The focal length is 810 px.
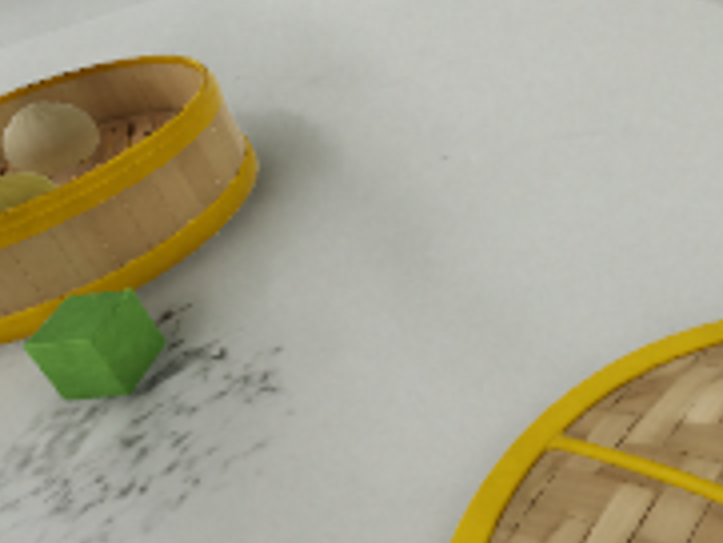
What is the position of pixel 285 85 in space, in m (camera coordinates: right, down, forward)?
(-0.052, -0.148, 0.664)

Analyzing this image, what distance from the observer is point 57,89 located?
619 millimetres

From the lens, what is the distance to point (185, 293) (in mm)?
455

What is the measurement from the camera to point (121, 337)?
39.6cm

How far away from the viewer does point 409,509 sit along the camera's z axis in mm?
286

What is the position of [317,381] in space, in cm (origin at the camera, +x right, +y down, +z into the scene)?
(-1.3, 4.4, 35.9)

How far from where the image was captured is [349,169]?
508 mm

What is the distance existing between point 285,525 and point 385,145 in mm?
275

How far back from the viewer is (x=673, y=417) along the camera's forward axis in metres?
0.24

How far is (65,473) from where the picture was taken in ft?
1.22

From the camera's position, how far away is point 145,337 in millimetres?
409
